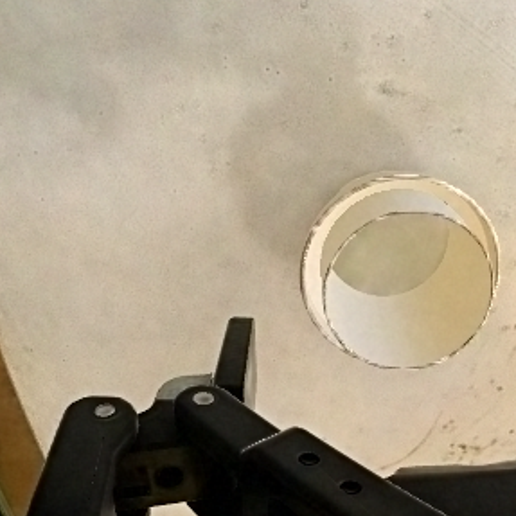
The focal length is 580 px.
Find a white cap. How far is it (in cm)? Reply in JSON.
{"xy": [396, 231], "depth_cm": 24.9}
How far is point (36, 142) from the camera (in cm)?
23.3
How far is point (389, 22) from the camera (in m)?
0.22
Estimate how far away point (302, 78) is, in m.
0.23
